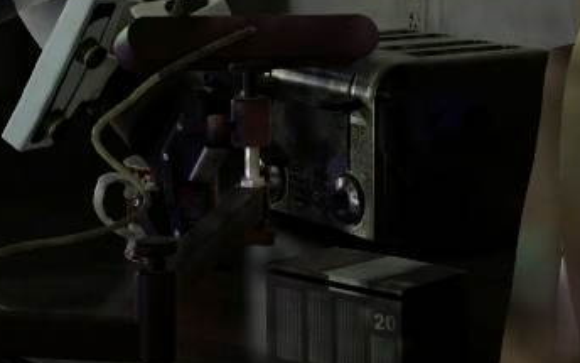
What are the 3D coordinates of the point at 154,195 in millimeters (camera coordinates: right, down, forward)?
(-100, 10, 1378)

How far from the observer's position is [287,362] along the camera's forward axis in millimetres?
1396

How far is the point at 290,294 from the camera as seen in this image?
54.40 inches

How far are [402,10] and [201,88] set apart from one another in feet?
2.65

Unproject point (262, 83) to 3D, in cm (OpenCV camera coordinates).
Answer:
(-2.0, -6.9, 131.5)

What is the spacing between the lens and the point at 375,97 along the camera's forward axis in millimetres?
1771

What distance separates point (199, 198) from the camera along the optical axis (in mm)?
1360

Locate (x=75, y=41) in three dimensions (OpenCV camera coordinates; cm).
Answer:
(-15.2, -9.9, 132.1)

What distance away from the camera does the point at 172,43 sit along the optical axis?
1.17 meters

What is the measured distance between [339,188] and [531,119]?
0.20 m

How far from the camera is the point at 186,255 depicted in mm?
1033

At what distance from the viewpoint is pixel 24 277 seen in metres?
1.72

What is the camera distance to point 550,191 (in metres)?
0.92

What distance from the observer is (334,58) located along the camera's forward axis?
1.21 meters

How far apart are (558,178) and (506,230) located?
0.94m
